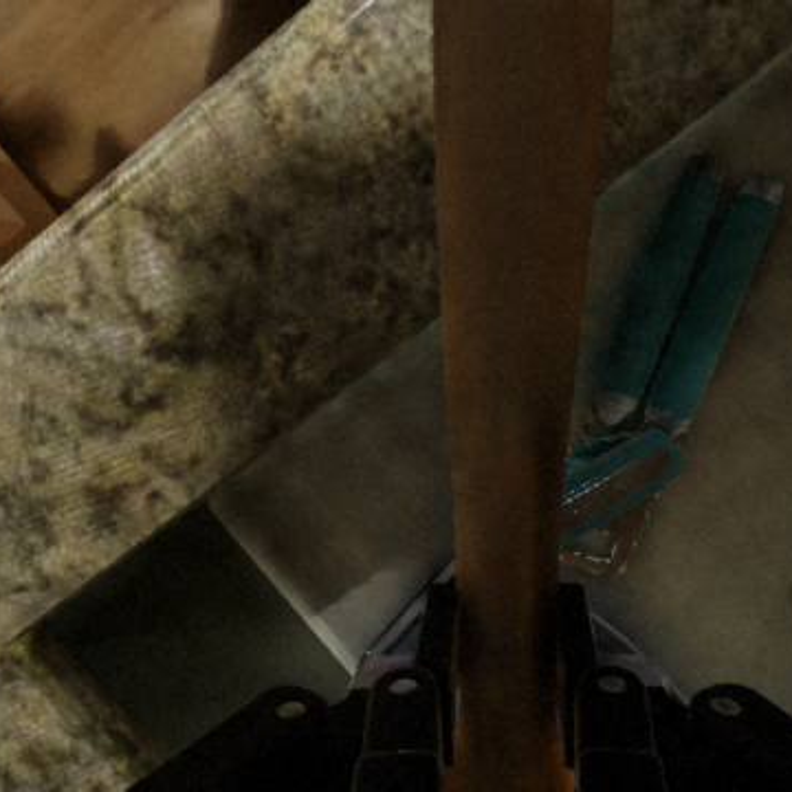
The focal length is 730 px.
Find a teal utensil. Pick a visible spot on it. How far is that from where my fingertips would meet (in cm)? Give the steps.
Where the fingertips would meet: pixel (506, 619), depth ≈ 17.3 cm
Teal utensil: pixel (612, 496), depth ≈ 33.3 cm
Forward = object depth - fingertip depth = 33.3 - 17.3 = 16.0 cm
Right of the fingertips ≈ 4.9 cm
Down from the fingertips ≈ -0.7 cm
Straight-line distance = √(forward² + right² + down²) = √(16.0² + 4.9² + (-0.7)²) = 16.7 cm
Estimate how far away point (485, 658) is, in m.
0.166
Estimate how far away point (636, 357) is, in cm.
34.7
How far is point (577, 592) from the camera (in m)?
0.163
